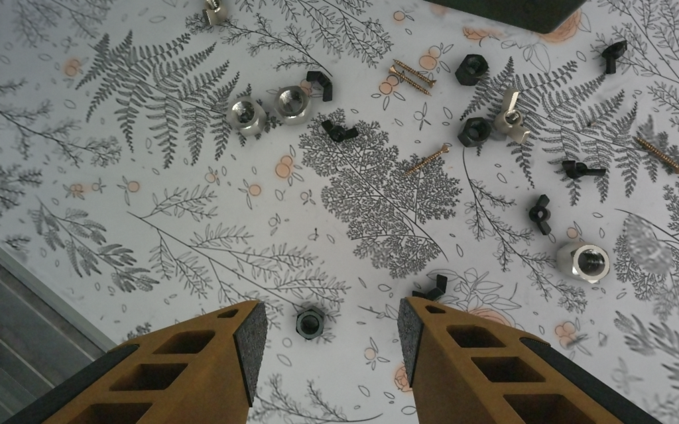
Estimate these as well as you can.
**Question:** Tell me the distance from the viewpoint to the black nut at (300, 318).
**Answer:** 16.8 centimetres

**Question:** Camera distance of the silver nut at (296, 93)?
**Answer:** 18.3 centimetres

**Question:** Pixel (591, 239) is how far from the camera?
**Answer:** 17.9 centimetres

**Question:** Determine whether pixel (620, 231) is positioned at a distance of less than 33 centimetres from the camera. Reply YES or NO.
**Answer:** YES

**Question:** I want to know how far the black nut at (300, 318) is from the silver nut at (296, 93).
**Answer:** 15.1 centimetres

**Question:** What distance separates pixel (652, 250) from the camera?
**Answer:** 17.7 centimetres

**Question:** If I'm looking through this camera, how far away is pixel (191, 123)?
**Answer:** 19.5 centimetres

**Question:** Length of the straight line joining pixel (270, 108) and pixel (595, 142)?
**Answer:** 23.2 centimetres

